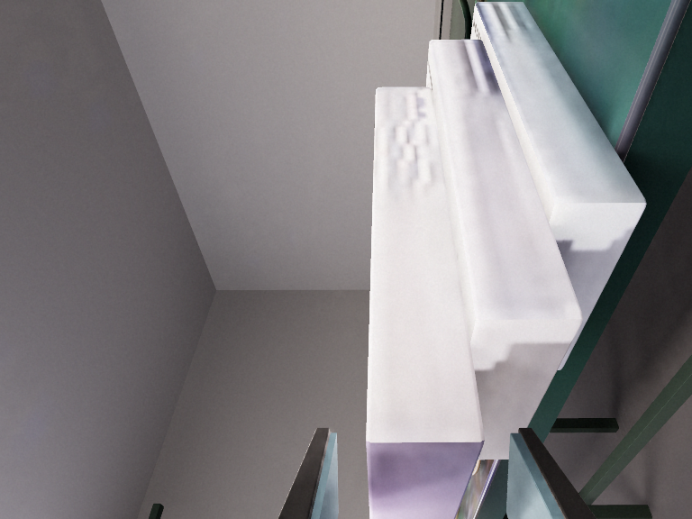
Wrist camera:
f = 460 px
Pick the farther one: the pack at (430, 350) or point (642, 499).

point (642, 499)

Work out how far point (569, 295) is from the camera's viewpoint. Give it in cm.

12.8 cm

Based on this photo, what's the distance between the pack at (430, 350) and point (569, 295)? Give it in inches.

1.7 in

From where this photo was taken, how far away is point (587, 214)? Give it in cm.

14.6 cm

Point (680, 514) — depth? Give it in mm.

1214 mm

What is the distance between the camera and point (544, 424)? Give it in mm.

316 mm

